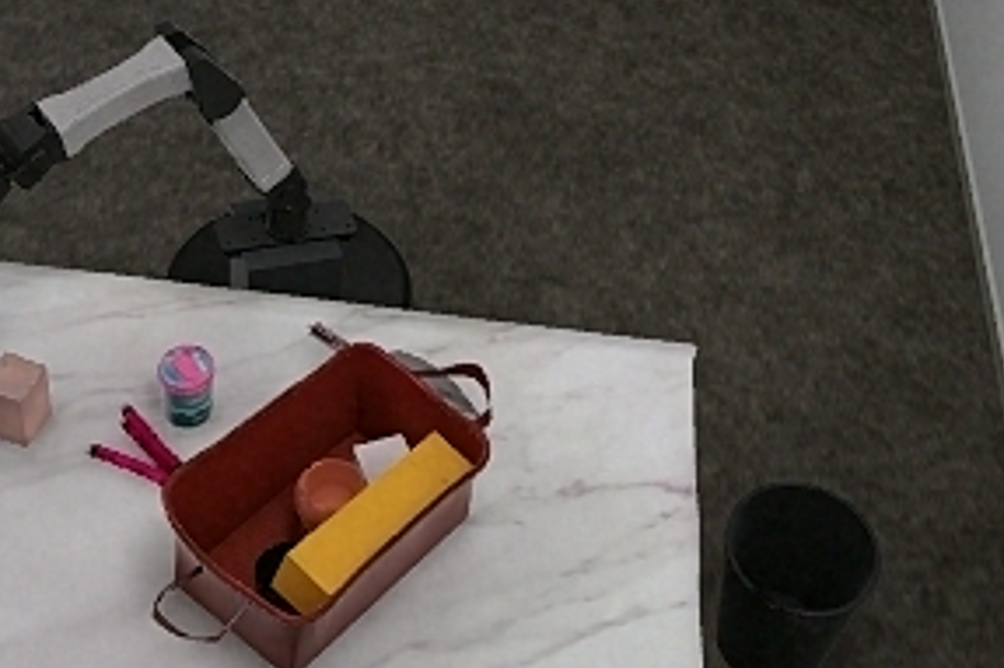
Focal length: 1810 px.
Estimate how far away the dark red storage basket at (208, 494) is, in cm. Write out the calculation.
Actual span: about 27.2 cm
Opposite edges: (248, 419), (398, 581)
Span in pixels = sqrt((398 - 248)^2 + (581 - 419)^2) = 221 px
Depth = focal length * actual span / span in pixels = 1810 * 27.2 / 221 = 222.8 cm
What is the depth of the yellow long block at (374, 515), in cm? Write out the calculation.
Actual span: about 28.1 cm
Opposite edges: (285, 597), (450, 446)
Span in pixels = sqrt((450 - 285)^2 + (597 - 446)^2) = 224 px
Depth = focal length * actual span / span in pixels = 1810 * 28.1 / 224 = 227.1 cm
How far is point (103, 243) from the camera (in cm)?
356.7
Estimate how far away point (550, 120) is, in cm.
399.8
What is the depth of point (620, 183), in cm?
387.6
